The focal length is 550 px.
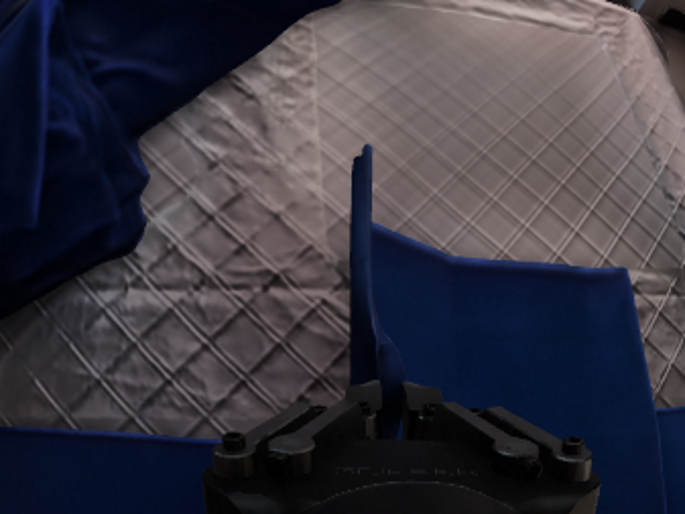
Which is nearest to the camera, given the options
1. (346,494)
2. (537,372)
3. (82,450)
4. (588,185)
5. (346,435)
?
(346,494)

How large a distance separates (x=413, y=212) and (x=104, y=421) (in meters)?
0.280

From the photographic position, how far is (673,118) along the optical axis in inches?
22.30

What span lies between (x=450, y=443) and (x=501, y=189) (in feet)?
1.190

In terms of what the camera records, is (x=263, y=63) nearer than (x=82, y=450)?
No

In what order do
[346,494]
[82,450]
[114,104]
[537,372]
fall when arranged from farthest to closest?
1. [114,104]
2. [537,372]
3. [82,450]
4. [346,494]

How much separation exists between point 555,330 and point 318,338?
0.595ft

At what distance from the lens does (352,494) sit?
87 mm

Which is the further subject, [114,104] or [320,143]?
[320,143]

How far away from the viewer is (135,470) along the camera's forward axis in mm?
313

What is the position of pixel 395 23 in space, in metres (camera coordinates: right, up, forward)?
(0.052, 0.249, 0.546)

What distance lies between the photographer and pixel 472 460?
0.123m

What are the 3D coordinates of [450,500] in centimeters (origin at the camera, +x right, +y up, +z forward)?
(1.7, -3.9, 8.0)

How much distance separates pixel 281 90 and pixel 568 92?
0.305m

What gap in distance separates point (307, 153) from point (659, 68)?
500mm

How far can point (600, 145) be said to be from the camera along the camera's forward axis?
51.5cm

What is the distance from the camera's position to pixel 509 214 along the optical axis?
45.2 cm

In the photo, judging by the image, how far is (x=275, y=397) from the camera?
1.160 feet

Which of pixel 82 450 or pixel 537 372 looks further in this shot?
pixel 537 372

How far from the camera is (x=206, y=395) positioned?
34.7 centimetres

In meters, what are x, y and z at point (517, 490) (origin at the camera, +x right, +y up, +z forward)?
(0.037, -0.050, 0.106)

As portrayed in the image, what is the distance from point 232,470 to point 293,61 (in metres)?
0.449

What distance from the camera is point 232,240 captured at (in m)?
0.402
